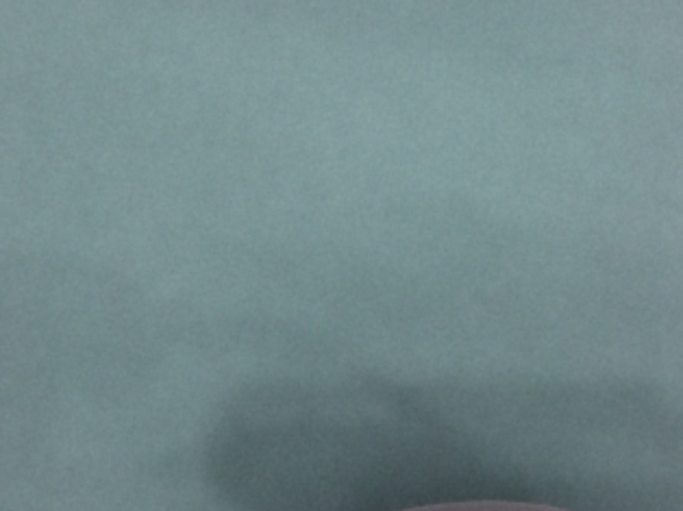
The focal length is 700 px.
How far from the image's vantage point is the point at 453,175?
5.39 inches

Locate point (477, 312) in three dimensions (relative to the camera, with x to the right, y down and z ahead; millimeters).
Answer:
(25, 11, 130)

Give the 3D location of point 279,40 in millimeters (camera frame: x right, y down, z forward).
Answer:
(-14, -47, 149)

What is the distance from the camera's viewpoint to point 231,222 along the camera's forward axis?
0.460 ft

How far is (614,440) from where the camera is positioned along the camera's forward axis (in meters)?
0.122

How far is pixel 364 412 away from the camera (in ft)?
0.423

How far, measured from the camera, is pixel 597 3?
142 millimetres

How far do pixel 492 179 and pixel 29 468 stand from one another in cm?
11.3

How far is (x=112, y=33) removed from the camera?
0.508 ft

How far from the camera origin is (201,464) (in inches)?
5.13

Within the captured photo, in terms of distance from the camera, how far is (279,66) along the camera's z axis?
0.482 ft

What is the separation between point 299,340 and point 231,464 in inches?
1.07

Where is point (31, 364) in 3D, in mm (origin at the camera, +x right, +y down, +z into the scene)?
(-66, 23, 139)

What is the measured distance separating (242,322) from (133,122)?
5.1 cm

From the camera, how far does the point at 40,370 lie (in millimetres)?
138

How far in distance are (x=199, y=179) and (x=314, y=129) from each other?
2.6 centimetres
